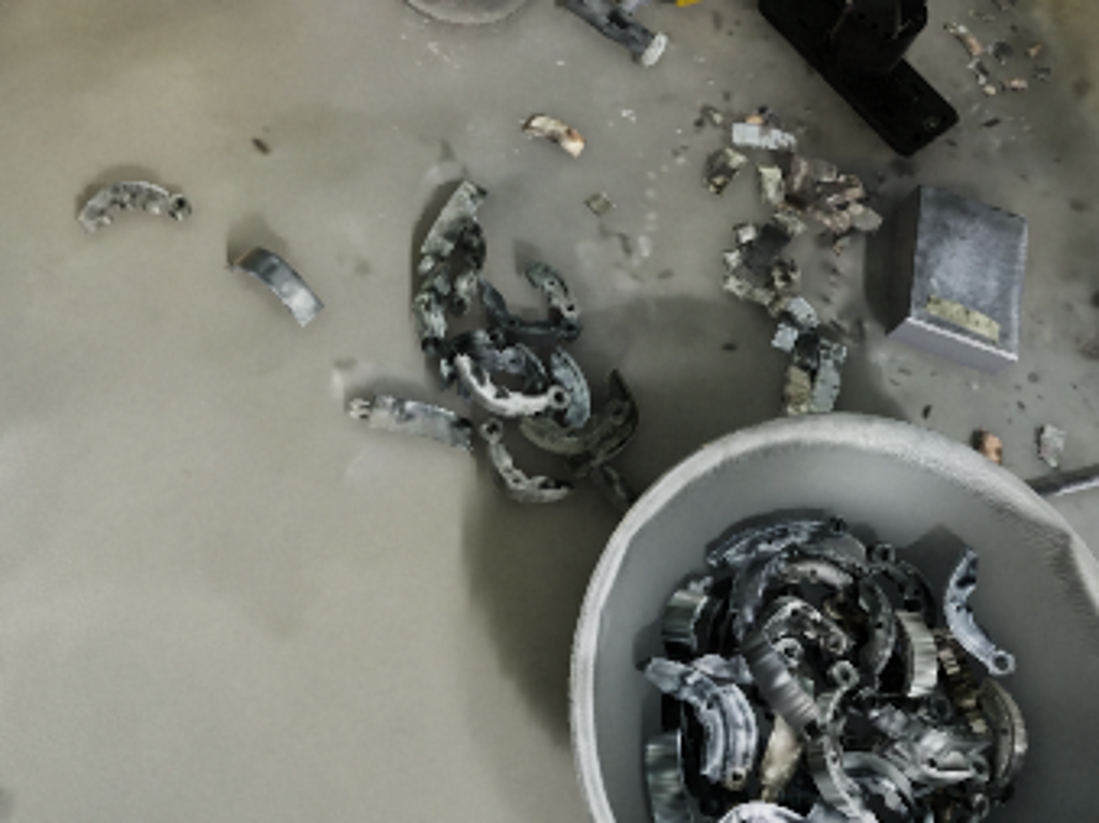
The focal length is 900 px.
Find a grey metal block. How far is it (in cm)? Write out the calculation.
Location: (957, 238)
Opposite edges: (950, 359), (967, 198)
Size in the image = √((967 − 950)² + (359 − 198)²) = 162 px
Real size ≈ 13.6 cm
Depth = focal length × real size / size in the image = 900 × 13.6 / 162 = 75.6 cm
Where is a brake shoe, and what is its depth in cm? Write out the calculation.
Location: (1009, 766)
Opposite edges: (1004, 686), (1004, 802)
Size in the image = 802 − 686 = 116 px
Real size ≈ 7.0 cm
Depth = focal length × real size / size in the image = 900 × 7.0 / 116 = 54.3 cm
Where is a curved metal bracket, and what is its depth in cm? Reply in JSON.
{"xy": [500, 458], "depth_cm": 62.6}
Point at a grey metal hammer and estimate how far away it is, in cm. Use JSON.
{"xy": [591, 11], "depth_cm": 76.4}
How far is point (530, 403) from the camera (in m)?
0.621
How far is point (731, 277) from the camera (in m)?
0.710
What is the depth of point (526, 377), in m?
0.648
